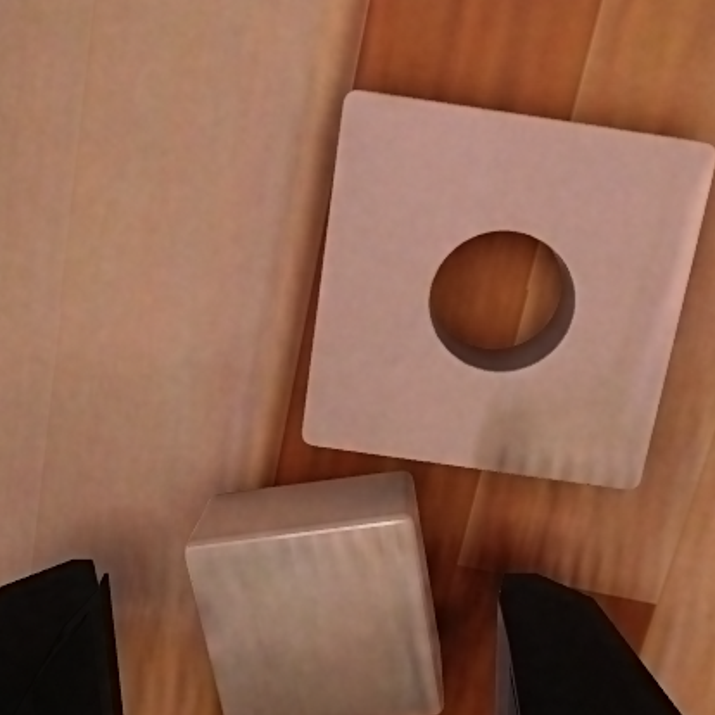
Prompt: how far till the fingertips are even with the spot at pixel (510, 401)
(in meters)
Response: Roughly 0.007 m.

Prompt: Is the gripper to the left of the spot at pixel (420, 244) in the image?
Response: yep

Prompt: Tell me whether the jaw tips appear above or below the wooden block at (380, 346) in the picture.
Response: The jaw tips appear below the wooden block at (380, 346) in the picture.

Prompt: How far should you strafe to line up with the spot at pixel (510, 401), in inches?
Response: Approximately 1.0 in right.

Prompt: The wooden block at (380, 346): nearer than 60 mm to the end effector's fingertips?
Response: yep

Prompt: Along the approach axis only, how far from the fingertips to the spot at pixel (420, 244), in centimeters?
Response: 0.7 cm forward.

